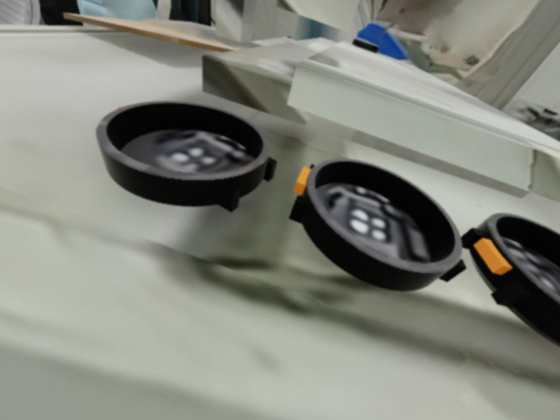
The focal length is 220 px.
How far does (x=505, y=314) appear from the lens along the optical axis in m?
0.061

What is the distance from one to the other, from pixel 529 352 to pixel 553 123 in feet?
1.211

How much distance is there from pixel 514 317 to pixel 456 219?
42mm

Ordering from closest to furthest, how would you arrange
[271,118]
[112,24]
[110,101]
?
[110,101]
[271,118]
[112,24]

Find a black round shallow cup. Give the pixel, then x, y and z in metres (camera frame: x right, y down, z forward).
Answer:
(398, 213), at (0.043, 0.001, 0.079)

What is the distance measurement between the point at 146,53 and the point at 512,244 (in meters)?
0.233

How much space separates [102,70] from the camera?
0.389 ft

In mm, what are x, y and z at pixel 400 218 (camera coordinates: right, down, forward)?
(43, 3, 77)

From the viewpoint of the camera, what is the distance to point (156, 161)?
2.72 inches

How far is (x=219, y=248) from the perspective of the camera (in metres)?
0.056

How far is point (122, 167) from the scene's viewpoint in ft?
0.172

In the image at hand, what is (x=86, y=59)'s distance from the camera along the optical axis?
124 millimetres

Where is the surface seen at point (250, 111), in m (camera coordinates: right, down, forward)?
(-0.017, -0.056, 0.126)

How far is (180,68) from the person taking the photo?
0.152m

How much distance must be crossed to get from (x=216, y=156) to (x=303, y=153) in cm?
4.2

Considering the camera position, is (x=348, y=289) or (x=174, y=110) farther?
(x=174, y=110)

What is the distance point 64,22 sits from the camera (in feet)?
1.859

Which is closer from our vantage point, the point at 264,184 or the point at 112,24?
the point at 264,184
